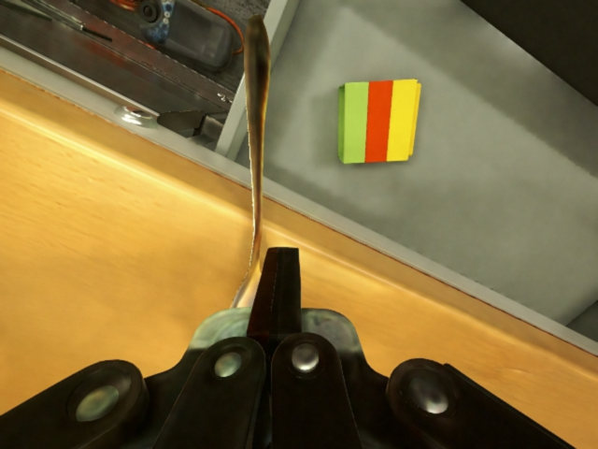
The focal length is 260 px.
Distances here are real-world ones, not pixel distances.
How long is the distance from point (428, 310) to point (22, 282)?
8.32 inches

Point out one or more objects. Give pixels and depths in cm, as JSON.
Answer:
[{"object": "metal spoon", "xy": [254, 96], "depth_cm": 11.1}, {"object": "striped toy block", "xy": [379, 150], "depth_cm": 22.5}]

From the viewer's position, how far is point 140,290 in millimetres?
133

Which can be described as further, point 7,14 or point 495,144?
point 495,144

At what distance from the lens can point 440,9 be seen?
21.2 cm

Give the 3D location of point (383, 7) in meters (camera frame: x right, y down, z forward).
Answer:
(0.069, -0.177, 0.210)

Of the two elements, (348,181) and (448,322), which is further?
(348,181)

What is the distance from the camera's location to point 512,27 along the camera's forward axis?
0.678 ft

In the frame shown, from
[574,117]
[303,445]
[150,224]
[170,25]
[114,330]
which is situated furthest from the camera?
[170,25]

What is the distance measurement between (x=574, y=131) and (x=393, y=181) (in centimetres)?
17.8

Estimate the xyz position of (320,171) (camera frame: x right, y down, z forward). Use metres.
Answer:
(0.023, -0.054, 0.265)

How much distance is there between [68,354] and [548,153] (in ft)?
1.410

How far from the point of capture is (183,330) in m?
0.144

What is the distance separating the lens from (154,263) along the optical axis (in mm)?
126

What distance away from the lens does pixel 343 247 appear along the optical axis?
0.140m

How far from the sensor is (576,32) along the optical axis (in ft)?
0.588

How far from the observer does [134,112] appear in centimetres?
14.5

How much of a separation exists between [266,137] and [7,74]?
168 millimetres
